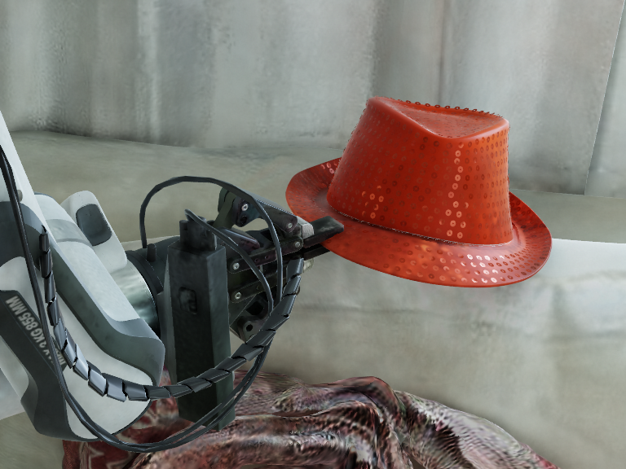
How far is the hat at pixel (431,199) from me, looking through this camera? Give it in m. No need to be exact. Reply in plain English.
I'd estimate 1.9 m.
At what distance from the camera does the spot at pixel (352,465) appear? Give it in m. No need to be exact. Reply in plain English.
Looks like 1.9 m.
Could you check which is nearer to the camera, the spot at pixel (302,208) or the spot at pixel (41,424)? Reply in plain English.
The spot at pixel (41,424) is closer.
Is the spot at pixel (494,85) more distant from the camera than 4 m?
no
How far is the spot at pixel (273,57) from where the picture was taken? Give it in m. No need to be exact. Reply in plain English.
The spot at pixel (273,57) sits about 2.2 m away.
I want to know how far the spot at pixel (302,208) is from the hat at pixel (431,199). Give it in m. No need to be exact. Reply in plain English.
~0.1 m
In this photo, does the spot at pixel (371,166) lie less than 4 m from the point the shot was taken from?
yes
